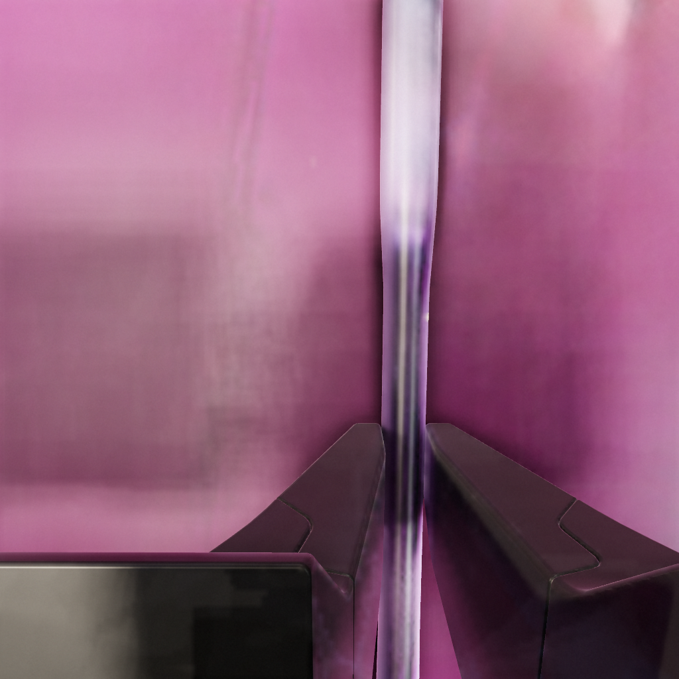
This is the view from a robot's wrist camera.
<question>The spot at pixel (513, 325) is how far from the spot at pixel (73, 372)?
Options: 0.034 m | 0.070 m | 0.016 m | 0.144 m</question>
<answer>0.070 m</answer>
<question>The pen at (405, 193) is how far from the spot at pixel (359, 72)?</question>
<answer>0.020 m</answer>
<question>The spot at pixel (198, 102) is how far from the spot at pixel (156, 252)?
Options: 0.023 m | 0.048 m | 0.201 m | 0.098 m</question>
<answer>0.023 m</answer>
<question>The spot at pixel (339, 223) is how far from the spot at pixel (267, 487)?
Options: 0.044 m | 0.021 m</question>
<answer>0.044 m</answer>
